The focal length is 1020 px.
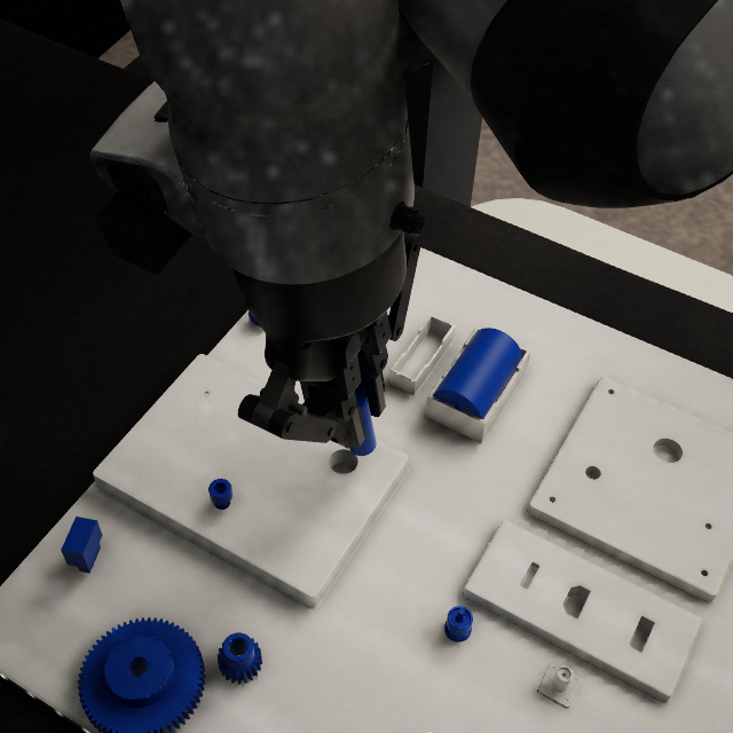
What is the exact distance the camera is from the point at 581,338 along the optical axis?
67.0 cm

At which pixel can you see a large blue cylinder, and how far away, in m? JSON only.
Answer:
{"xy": [467, 384], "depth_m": 0.602}

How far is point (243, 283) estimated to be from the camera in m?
0.422

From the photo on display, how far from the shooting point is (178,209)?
399 millimetres

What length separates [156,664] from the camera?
0.503 m

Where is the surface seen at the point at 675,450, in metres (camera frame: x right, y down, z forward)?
(0.186, 0.051, 0.615)

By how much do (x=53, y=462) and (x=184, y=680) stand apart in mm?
170

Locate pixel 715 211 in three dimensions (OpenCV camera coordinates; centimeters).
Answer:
(66.5, -29.6, 194.5)

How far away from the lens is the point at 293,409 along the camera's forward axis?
1.522 feet

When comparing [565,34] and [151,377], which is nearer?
[565,34]

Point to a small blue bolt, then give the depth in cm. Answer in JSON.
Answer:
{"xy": [223, 498], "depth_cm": 55.7}

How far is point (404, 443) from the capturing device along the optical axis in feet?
2.016

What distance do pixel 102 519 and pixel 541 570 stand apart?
0.809ft

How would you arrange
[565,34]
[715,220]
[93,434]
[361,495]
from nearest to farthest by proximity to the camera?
[565,34] → [361,495] → [93,434] → [715,220]

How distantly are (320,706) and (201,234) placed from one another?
254 mm

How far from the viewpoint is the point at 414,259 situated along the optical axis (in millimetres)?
510

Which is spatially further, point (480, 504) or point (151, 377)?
point (151, 377)

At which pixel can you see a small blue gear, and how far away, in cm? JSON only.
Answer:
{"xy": [252, 660], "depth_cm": 51.5}

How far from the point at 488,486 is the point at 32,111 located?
48.8 cm

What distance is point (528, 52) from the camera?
272mm
